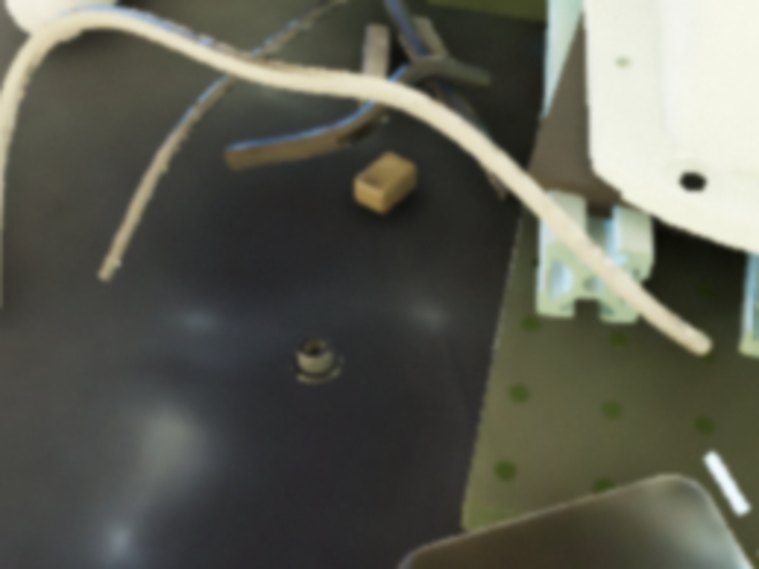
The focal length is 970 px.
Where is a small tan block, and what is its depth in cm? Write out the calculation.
Pixel: (385, 189)
Edges: (362, 202), (410, 161)
Apparent size = sqrt((410 - 362)^2 + (202 - 161)^2) = 63 px
True size ≈ 2.1 cm
Depth = focal length * true size / apparent size = 970 * 2.1 / 63 = 32.3 cm
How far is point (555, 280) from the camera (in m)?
0.283
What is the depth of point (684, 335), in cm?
24.6
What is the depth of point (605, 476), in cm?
24.8
